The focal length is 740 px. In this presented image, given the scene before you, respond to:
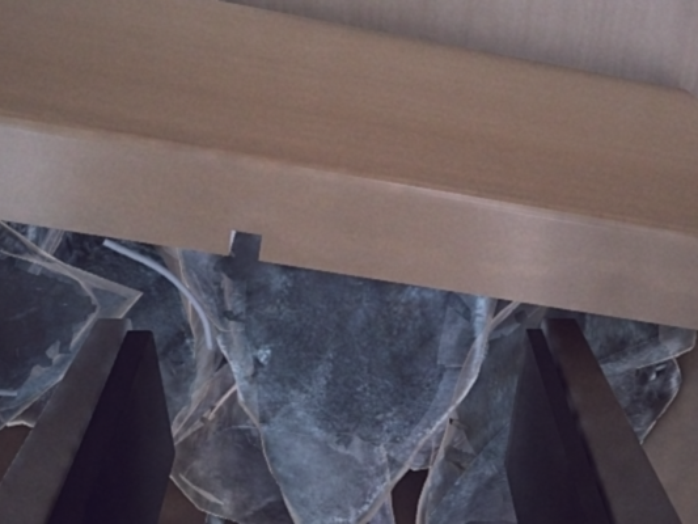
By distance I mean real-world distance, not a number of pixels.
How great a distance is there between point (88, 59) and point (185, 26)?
0.088 ft

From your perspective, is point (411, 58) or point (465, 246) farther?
point (411, 58)

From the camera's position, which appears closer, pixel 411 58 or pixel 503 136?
pixel 503 136

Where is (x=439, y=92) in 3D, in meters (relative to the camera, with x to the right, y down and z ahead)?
(0.014, -0.025, 0.111)

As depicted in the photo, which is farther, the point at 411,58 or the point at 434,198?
the point at 411,58

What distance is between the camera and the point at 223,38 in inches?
4.50

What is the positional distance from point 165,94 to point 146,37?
2.5 centimetres

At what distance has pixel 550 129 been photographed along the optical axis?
0.344ft

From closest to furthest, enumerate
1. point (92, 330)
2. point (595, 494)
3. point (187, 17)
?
point (595, 494) → point (92, 330) → point (187, 17)

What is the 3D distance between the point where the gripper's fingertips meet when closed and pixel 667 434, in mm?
55

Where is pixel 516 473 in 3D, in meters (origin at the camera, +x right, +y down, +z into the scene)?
(0.022, 0.027, 0.095)

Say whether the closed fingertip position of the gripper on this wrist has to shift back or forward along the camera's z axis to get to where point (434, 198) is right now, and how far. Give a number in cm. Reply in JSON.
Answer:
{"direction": "back", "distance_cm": 2.0}

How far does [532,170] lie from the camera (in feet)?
0.289

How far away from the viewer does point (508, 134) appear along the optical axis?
3.89 inches

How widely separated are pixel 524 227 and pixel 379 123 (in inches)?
0.95

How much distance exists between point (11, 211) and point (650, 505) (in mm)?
70

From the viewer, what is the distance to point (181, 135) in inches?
3.04

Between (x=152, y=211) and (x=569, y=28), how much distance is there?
0.098 m

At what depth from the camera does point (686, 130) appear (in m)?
0.119

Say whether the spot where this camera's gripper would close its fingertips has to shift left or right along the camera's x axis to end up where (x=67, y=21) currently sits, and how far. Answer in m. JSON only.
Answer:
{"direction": "left", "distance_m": 0.039}

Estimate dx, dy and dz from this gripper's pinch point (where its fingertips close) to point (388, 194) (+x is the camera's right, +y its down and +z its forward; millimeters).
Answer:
(6, -25, -20)

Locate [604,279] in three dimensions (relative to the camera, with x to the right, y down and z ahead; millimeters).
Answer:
(29, 2, 83)

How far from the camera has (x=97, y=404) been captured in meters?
0.080

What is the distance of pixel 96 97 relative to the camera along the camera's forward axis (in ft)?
0.270

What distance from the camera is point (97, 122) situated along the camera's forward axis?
0.076 metres

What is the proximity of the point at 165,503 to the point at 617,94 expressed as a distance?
0.358 ft

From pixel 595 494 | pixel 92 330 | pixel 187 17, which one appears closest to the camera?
pixel 595 494
